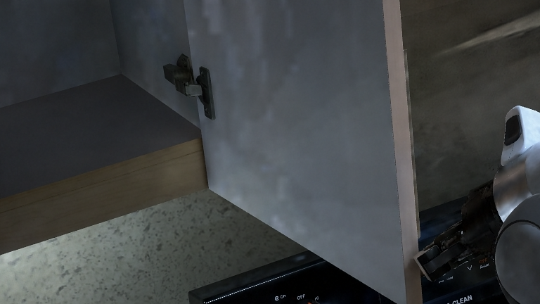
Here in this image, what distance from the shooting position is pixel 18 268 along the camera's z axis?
6.492ft

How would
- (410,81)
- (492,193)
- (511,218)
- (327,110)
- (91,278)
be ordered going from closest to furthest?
(511,218) < (492,193) < (327,110) < (91,278) < (410,81)

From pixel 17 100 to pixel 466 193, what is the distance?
0.76 meters

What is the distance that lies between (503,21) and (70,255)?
75.1 centimetres

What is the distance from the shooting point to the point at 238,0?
60.60 inches

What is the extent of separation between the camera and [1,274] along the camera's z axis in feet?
6.46

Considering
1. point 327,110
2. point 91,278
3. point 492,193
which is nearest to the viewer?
point 492,193

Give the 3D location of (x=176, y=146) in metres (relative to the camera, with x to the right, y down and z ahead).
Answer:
(-0.110, -0.007, 1.712)

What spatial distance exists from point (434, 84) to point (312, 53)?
793mm

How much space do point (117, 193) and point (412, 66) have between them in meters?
0.64

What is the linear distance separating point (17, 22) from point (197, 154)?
33.0 cm

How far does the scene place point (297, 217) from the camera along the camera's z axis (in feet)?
5.14

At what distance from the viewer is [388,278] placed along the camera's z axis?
1.44m

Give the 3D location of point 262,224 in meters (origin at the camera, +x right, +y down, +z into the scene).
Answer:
(-0.011, 0.106, 2.137)

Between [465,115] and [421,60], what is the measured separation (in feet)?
0.43

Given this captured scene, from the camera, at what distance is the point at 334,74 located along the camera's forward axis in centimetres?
141.2

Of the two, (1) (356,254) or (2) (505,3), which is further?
(2) (505,3)

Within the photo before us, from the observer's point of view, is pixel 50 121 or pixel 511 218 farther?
pixel 50 121

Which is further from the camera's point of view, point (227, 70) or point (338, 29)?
point (227, 70)

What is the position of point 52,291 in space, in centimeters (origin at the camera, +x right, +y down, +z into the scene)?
(-30.2, 19.4, 201.3)

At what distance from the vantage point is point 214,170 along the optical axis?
171.7 centimetres

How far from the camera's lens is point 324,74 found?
1428 mm

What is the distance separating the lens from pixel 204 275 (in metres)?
2.12
